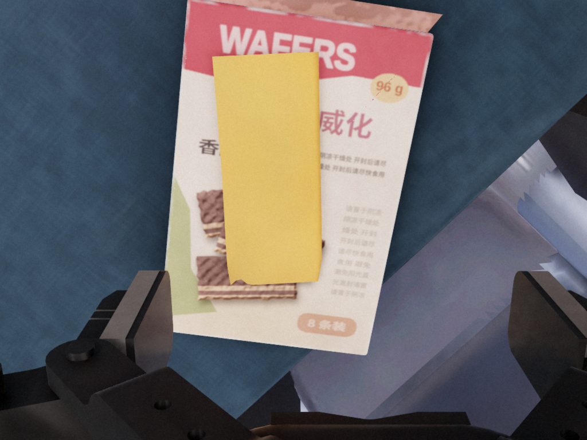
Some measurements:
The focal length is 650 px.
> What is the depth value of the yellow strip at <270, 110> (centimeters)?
27.4 cm
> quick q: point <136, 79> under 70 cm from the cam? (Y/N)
Y
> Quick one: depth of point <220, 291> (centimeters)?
30.3 cm
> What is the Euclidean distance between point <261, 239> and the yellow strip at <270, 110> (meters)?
0.058 m
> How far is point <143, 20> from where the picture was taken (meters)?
0.293 m
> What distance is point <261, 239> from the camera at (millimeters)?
293 mm
